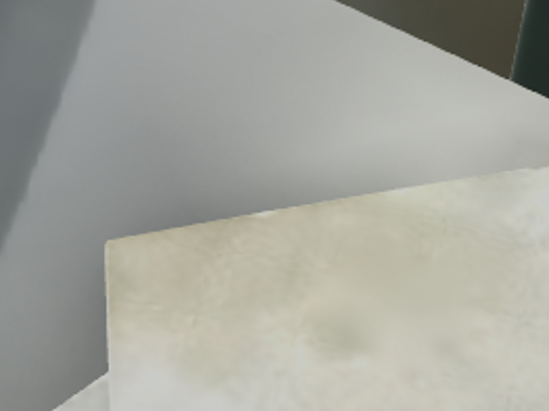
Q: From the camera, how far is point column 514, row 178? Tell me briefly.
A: The camera is 29.5 centimeters from point column 514, row 178.
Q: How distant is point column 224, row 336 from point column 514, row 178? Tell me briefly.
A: Roughly 6.6 centimeters.
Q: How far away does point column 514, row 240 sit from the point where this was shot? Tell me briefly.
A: About 28.4 centimeters.
